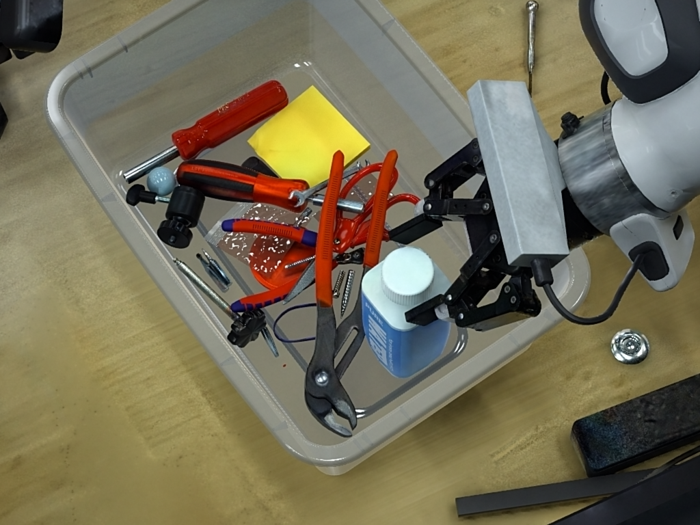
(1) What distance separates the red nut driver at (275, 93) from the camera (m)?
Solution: About 1.73 m
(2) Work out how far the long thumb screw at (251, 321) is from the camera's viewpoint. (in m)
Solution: About 1.64 m
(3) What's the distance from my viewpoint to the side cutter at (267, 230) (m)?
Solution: About 1.68 m
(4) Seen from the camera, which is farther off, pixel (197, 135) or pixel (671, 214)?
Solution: Pixel (197, 135)
